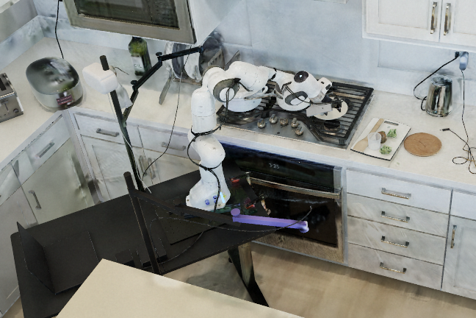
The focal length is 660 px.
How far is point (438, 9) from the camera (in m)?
2.95
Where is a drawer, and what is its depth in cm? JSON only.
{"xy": [437, 198], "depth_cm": 322.8}
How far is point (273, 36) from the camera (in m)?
3.77
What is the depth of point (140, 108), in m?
3.77
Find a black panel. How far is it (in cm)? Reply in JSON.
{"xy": [71, 260], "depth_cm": 310.9}
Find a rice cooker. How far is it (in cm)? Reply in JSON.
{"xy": [59, 89], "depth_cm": 369.9}
